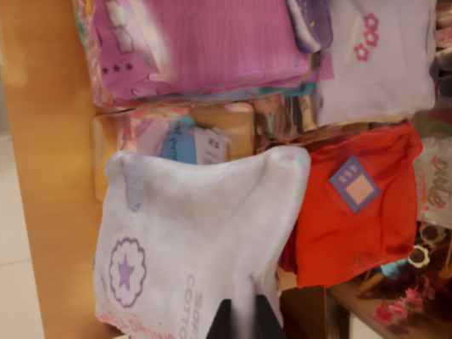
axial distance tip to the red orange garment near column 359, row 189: 11.8 inches
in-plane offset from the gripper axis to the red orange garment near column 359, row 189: 6.7 inches right and 5.1 inches down
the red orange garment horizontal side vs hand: Right
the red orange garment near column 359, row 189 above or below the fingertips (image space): Above
